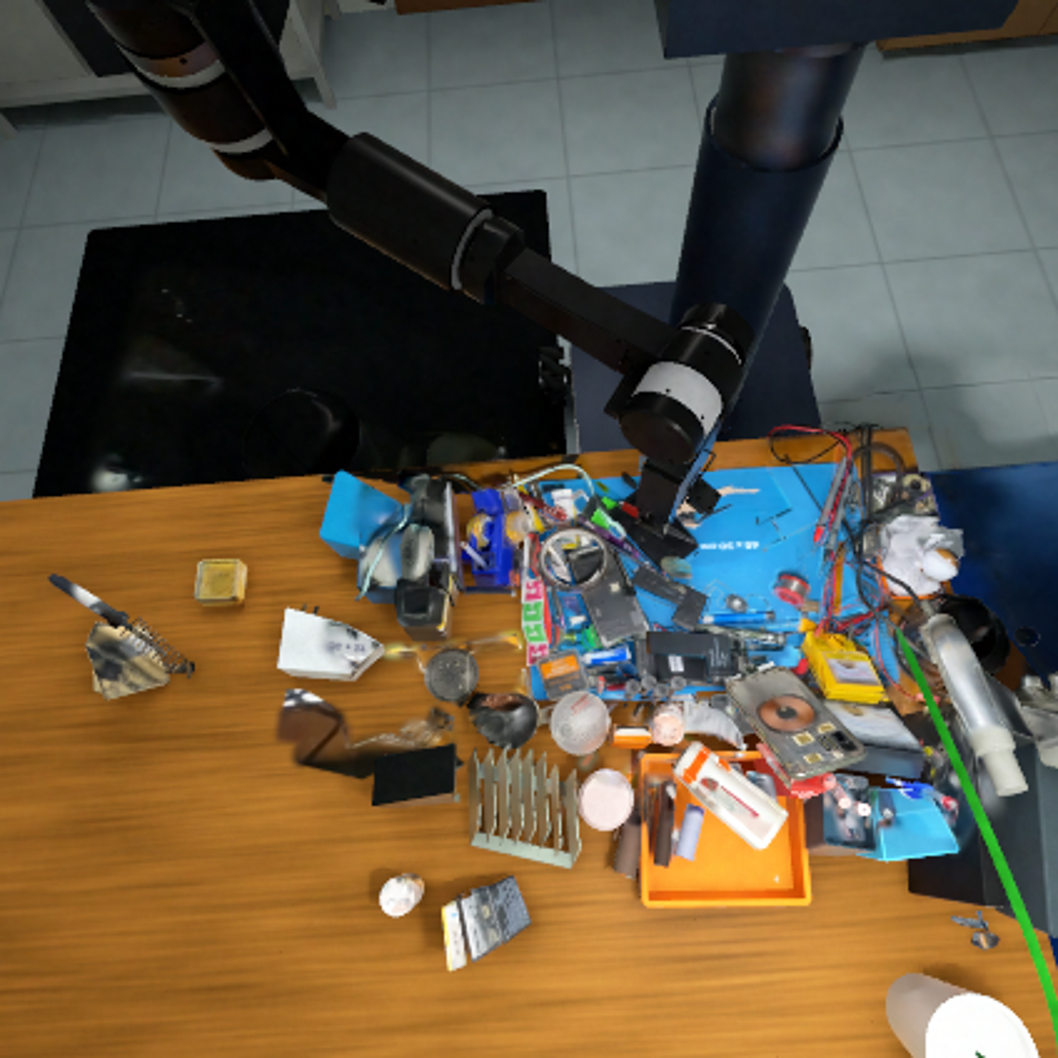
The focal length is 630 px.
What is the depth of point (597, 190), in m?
1.79
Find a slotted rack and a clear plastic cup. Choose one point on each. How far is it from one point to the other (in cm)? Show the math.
Slotted rack: at (555, 857), depth ≈ 71.5 cm
Clear plastic cup: at (572, 732), depth ≈ 68.7 cm
Offset across the image ≈ 15.0 cm
Depth offset = 71.5 - 68.7 = 2.8 cm
Total distance = √(offset across the image² + depth offset²) = √(15.0² + 2.8²) = 15.3 cm
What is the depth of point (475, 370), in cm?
161.5
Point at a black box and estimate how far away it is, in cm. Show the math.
Location: (415, 774)
Edge pixels: (374, 781), (456, 772)
Apparent size = √((456 - 374)² + (781 - 772)²) = 82 px
Real size ≈ 8.9 cm
Depth = focal length · real size / apparent size = 630 · 8.9 / 82 = 68.4 cm
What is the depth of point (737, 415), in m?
1.24
